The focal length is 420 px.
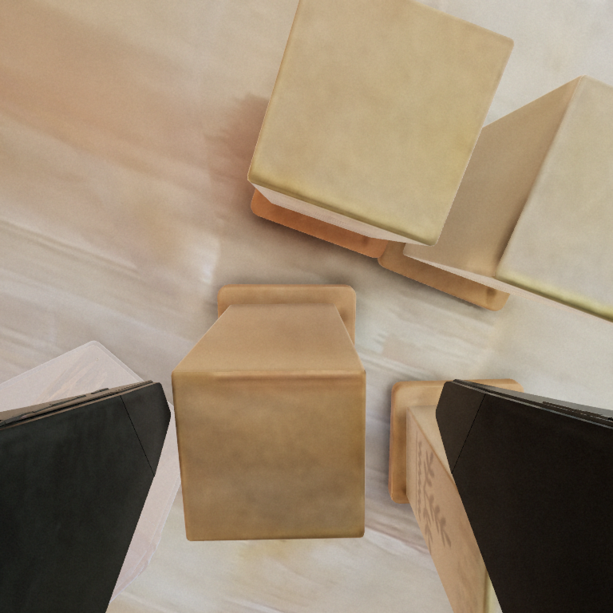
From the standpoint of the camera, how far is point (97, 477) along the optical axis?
6.2 centimetres

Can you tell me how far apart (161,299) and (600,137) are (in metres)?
0.152

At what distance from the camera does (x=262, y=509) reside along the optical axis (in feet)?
0.313

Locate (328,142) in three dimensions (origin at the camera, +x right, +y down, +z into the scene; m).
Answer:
(0.004, -0.033, 0.083)

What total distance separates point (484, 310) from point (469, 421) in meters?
0.112

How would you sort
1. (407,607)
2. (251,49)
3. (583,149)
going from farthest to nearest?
(407,607) > (251,49) > (583,149)

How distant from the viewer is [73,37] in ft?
0.502

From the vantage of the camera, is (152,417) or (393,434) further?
(393,434)

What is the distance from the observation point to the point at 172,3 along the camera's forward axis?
0.497ft

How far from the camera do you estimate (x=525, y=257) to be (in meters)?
0.086

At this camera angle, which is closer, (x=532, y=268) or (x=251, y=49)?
(x=532, y=268)

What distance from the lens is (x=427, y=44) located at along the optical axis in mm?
80

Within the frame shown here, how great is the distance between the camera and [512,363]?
181 millimetres

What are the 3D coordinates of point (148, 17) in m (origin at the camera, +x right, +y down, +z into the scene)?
(-0.058, -0.106, 0.152)

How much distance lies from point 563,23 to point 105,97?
0.573 feet

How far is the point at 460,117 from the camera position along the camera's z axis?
8.2 centimetres

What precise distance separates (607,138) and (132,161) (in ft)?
0.498

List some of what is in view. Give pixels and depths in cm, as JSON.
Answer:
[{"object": "wooden holder", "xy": [277, 294], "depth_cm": 16.5}]
